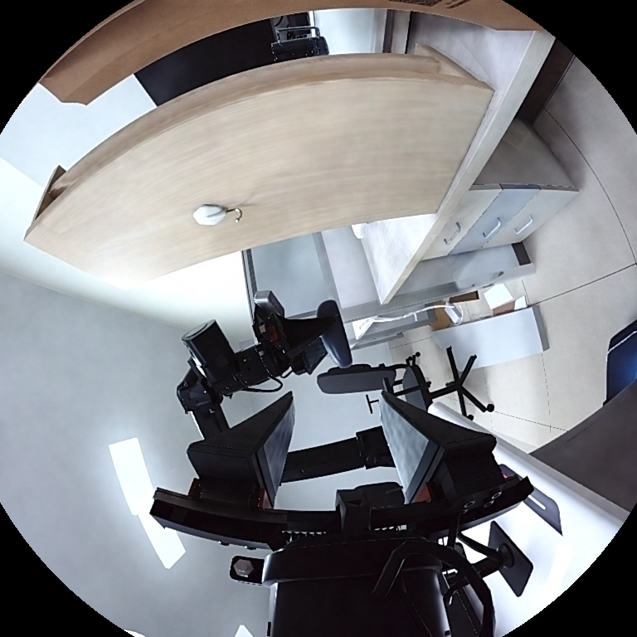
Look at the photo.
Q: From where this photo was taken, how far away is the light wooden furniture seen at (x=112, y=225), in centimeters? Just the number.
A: 18.8
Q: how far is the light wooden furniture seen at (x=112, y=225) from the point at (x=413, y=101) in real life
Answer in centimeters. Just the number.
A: 29.8
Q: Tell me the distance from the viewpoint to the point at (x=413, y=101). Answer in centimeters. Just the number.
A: 13.4
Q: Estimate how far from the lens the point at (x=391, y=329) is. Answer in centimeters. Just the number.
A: 203.9
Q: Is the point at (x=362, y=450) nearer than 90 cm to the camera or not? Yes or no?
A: yes
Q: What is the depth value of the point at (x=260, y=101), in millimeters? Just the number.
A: 123
